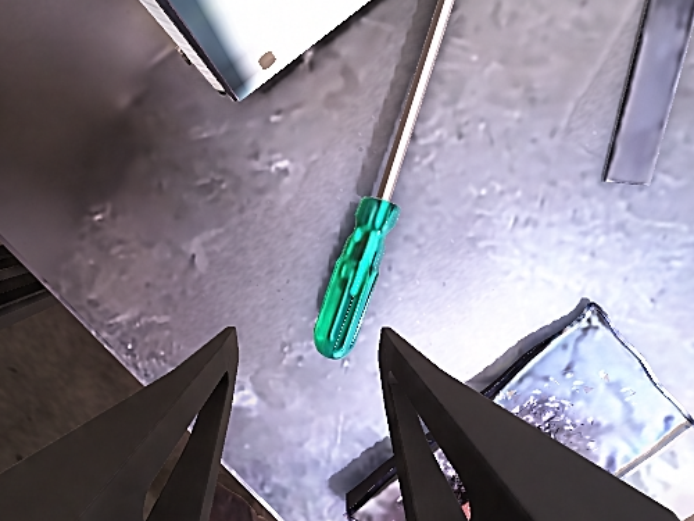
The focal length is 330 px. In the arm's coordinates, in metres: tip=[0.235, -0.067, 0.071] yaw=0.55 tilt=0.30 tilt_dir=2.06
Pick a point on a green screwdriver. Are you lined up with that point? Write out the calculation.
Green screwdriver: at (335, 314)
Spot straight below the gripper: (306, 278)
Error right in the picture ≈ 0.015 m
Error up in the picture ≈ -0.014 m
Picture right, in the arm's axes = (cos(yaw), sin(yaw)) = (cos(0.55), sin(0.55)) = (0.853, 0.523)
Picture up, in the arm's axes = (-sin(yaw), cos(yaw)) = (-0.523, 0.853)
Move = error right × picture right + error up × picture up = 0.015 × (0.853, 0.523) + (-0.014) × (-0.523, 0.853) = (0.020, -0.004) m
Goal = tip + move = (0.235, -0.067) + (0.020, -0.004) = (0.255, -0.071) m
Length of the move = √(0.020² + (-0.004)²) = 0.02040 m
Lined up (within 0.02 m)? 0.02040 ≥ 0.02, so no
